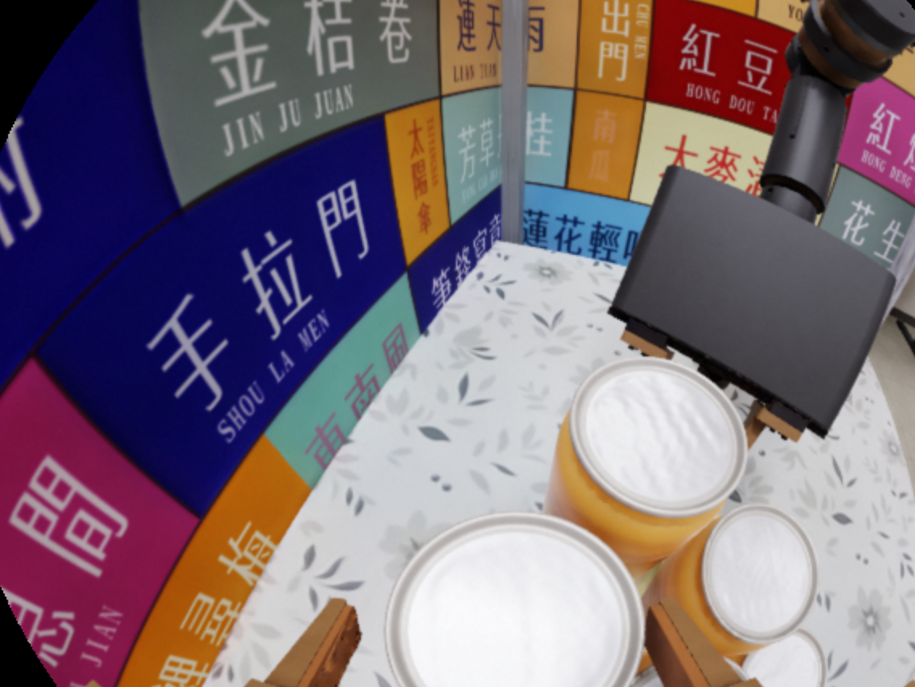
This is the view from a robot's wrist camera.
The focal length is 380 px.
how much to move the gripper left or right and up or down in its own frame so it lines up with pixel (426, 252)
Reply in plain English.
You'd move 90 millimetres to the left and 180 millimetres up.
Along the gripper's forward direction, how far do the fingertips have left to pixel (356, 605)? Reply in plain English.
About 158 millimetres.
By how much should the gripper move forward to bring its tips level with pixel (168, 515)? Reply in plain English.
86 millimetres more.
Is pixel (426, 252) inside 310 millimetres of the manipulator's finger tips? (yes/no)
No
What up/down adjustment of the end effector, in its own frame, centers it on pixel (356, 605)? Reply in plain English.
The up/down move of the end effector in its own frame that lines it up with pixel (356, 605) is 132 millimetres down.
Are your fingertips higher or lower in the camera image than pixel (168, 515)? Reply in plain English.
The fingertips are lower in the camera image.
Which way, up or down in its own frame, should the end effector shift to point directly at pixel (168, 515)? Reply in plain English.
For pointing at pixel (168, 515), the required vertical shift in the end effector's frame is down.
